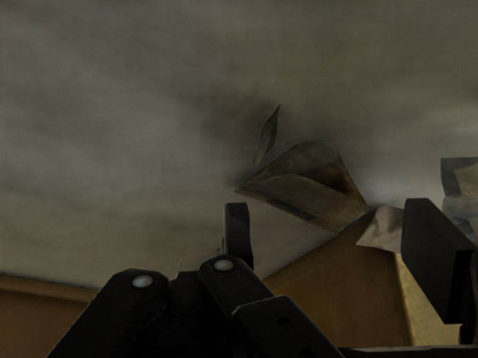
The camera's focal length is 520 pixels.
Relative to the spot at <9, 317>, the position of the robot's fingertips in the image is higher.
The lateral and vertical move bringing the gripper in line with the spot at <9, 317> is 15.5 cm left and 10.5 cm down.
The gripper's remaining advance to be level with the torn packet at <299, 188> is 2.5 cm.
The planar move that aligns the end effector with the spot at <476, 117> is 6.2 cm right and 2.7 cm up.
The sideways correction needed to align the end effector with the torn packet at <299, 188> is 0.4 cm left.
